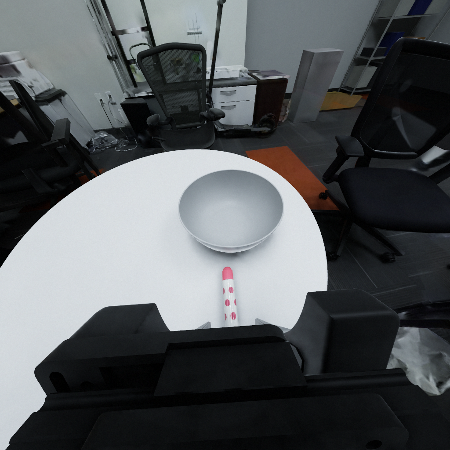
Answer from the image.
Straight-line range from the fingertips to the gray bowl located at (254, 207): 211mm.
Horizontally, pixel (162, 205) is offset from the gripper to the left.
Getting the TCP in line with pixel (258, 169) takes 90mm to the right and 182mm up.
Measured sideways from the fingers, the position of pixel (187, 263) is 72mm to the left.
The distance from the fingertips to the polka dot tube located at (233, 317) is 45mm.
